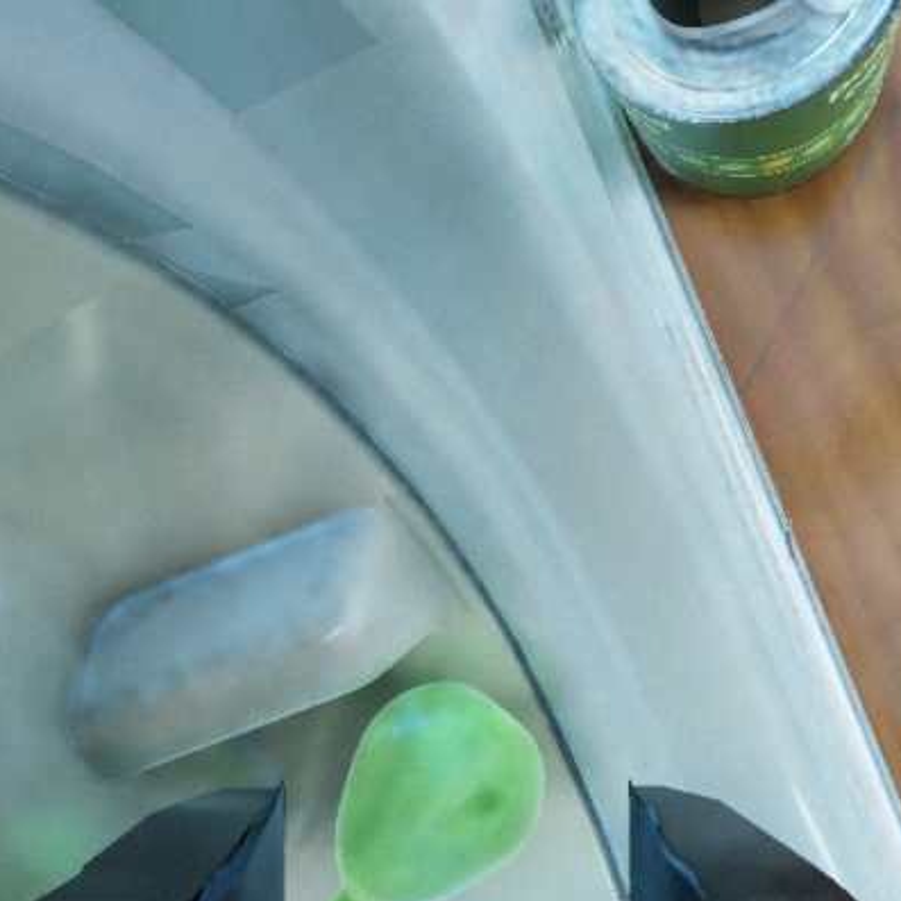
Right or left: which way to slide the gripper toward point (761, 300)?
Point (761, 300)? right.

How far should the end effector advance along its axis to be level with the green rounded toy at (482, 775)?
Roughly 0.021 m ahead of the tips.

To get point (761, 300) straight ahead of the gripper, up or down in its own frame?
Shift up.

